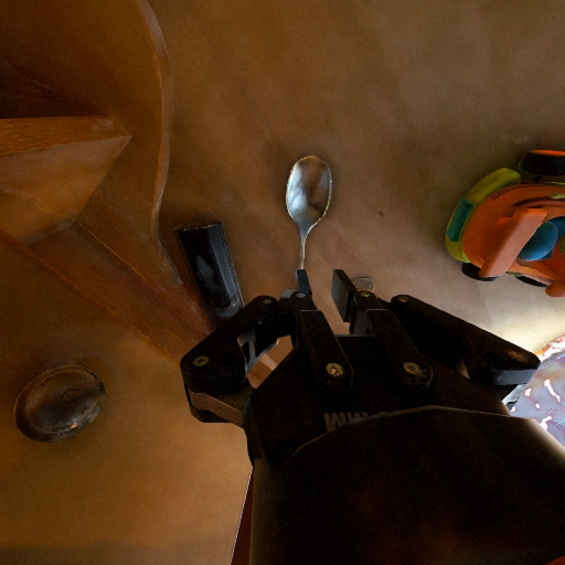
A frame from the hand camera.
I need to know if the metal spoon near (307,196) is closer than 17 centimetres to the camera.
no
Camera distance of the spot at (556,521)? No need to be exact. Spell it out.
three centimetres
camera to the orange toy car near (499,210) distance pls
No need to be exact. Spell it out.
sixteen centimetres
